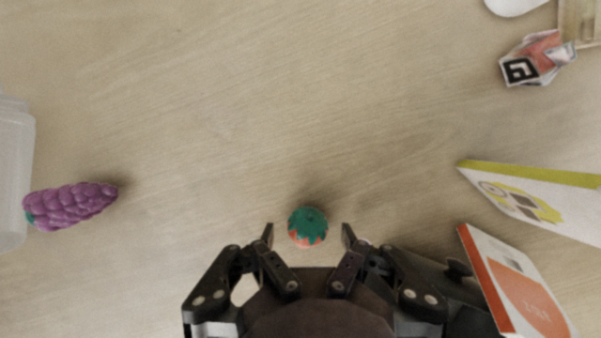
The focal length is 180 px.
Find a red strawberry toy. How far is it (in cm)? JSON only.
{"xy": [301, 229], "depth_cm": 17.6}
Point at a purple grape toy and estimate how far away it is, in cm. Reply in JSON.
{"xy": [79, 207], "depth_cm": 17.8}
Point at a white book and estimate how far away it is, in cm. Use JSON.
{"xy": [557, 205], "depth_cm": 14.2}
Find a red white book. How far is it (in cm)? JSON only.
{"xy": [538, 313], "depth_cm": 16.1}
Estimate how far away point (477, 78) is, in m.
0.193
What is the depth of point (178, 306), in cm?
23.6
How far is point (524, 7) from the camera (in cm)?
16.7
